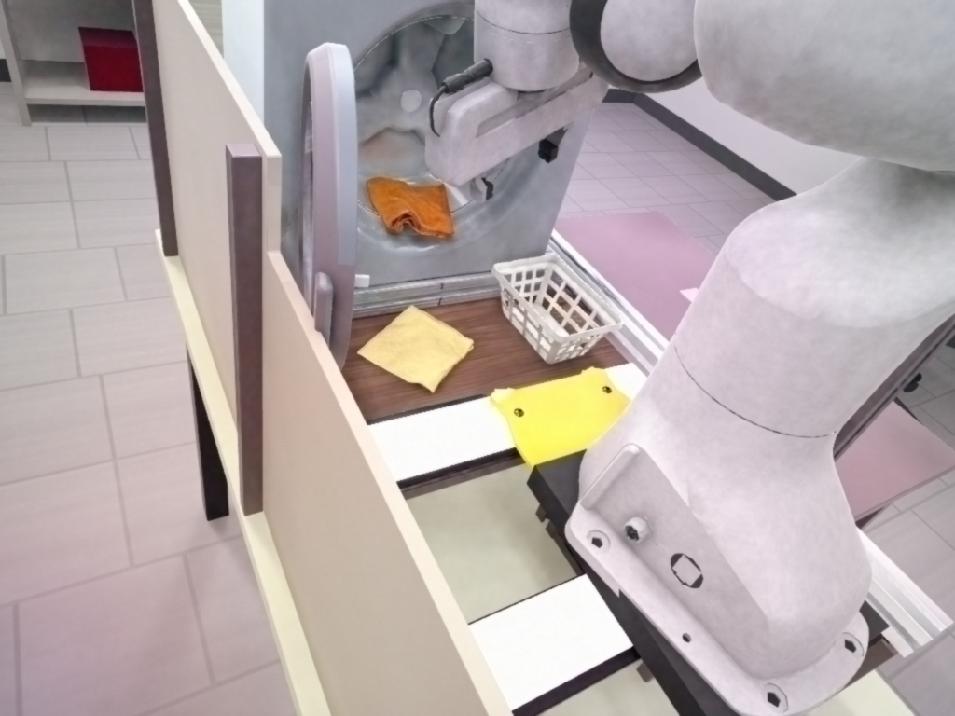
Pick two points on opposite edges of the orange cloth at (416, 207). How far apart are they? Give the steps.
Real size ≈ 9.5 cm
Edges: (371, 203), (450, 210)
Apparent size = √((450 − 371)² + (210 − 203)²) = 79 px
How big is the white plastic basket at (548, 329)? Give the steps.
Real size ≈ 14.9 cm
Edges: (513, 260), (590, 347)
Apparent size = √((590 − 513)² + (347 − 260)²) = 116 px
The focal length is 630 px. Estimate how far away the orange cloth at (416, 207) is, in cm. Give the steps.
Distance from the camera = focal length × real size / apparent size = 630 × 9.5 / 79 = 75.8 cm
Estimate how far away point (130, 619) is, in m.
1.261
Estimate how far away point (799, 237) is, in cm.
31.5
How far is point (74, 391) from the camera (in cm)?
164.0
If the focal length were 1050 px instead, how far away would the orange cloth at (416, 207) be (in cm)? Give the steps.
Distance from the camera = focal length × real size / apparent size = 1050 × 9.5 / 79 = 126.3 cm
